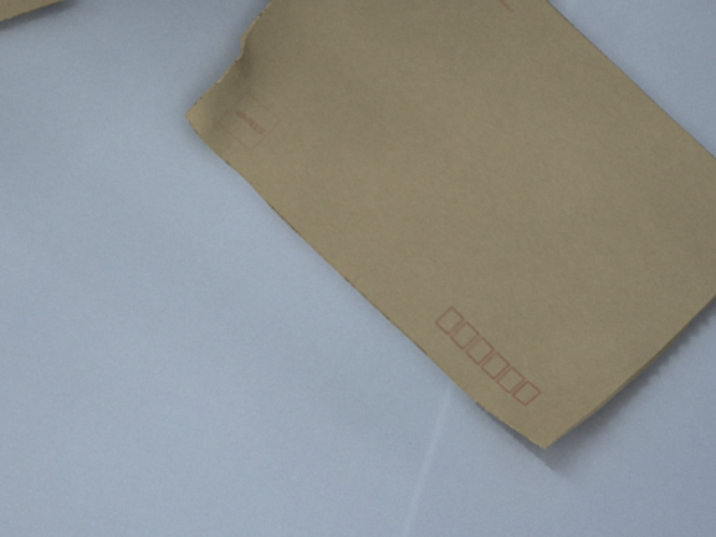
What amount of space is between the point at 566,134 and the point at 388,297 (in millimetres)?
114

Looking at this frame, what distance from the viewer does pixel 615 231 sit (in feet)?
5.66

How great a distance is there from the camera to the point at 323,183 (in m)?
1.73

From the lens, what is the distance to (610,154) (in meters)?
1.74

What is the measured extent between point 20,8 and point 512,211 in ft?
0.82

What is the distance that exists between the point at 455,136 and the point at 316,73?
71 mm

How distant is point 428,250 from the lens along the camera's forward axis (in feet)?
5.66

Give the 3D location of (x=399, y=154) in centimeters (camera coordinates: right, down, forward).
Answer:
(1.9, -5.3, 173.5)

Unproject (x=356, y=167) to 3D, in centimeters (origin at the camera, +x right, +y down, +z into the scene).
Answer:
(-0.1, -4.7, 173.3)

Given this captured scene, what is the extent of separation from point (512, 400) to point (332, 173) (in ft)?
0.45

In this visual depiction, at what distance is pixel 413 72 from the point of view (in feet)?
5.72

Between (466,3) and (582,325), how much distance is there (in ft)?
0.53

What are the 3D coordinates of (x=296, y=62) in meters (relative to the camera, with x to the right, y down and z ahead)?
(-0.029, -0.096, 1.742)

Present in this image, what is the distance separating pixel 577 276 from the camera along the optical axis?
1.72 meters

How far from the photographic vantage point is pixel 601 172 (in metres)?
1.73

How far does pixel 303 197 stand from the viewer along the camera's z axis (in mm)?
1730

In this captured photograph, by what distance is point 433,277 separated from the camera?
1724mm

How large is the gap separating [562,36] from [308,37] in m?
0.12
